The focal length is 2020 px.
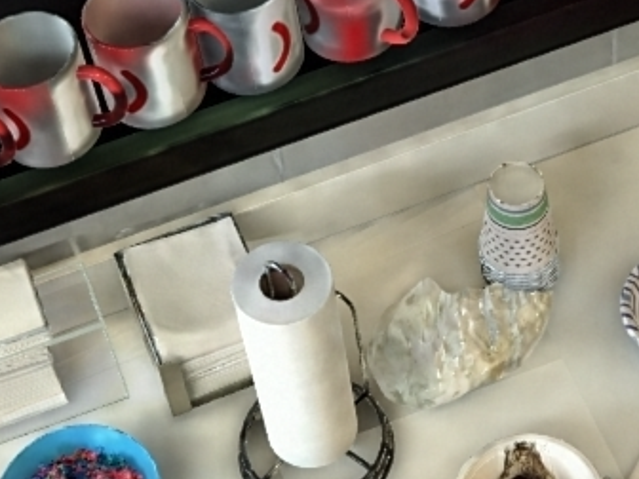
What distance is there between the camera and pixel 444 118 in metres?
2.254

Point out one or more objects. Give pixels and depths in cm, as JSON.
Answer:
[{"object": "plastic holder", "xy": [29, 375], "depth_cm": 212.7}]

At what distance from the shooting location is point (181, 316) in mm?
2138

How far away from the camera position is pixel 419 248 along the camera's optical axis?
7.537 feet

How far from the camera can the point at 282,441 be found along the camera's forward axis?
2.074 metres

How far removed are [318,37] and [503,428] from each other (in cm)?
69.1

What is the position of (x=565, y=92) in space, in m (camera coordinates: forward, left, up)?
(2.272, -0.277, 0.166)

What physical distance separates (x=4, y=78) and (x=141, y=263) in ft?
1.984

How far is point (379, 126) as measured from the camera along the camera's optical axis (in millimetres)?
2224

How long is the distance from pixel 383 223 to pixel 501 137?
16.8cm

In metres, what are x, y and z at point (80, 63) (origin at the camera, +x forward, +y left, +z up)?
(1.540, 0.182, 0.134)

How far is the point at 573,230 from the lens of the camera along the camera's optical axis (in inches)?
90.08

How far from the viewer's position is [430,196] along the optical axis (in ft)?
7.639

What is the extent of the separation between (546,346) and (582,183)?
224 mm

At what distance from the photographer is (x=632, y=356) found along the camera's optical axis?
2.187 m
